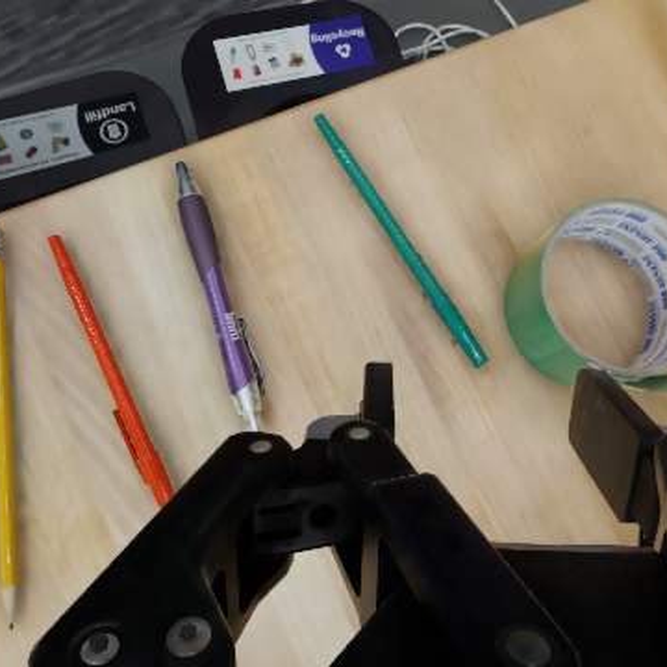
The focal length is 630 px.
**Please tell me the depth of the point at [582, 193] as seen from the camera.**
Roughly 34.2 cm from the viewpoint.

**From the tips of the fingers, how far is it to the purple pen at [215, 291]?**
16.4 cm.

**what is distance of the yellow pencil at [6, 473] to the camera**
The depth is 27.5 cm.

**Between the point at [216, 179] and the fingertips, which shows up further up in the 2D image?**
In the 2D image, the point at [216, 179] appears further up.

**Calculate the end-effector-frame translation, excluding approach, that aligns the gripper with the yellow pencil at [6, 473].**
Approximately 18.7 cm to the left and 7.9 cm down.

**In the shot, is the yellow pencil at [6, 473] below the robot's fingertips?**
Yes.

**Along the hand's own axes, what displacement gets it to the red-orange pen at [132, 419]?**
13.6 cm to the left, 6.1 cm down and 9.5 cm forward, gripper frame.

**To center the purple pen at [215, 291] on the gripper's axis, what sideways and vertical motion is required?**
The alignment correction needed for the purple pen at [215, 291] in the gripper's own frame is 10.2 cm to the left and 1.2 cm down.

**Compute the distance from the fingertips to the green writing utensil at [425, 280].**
Something like 14.8 cm.

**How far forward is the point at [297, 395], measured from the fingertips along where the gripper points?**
11.8 cm along the approach axis.

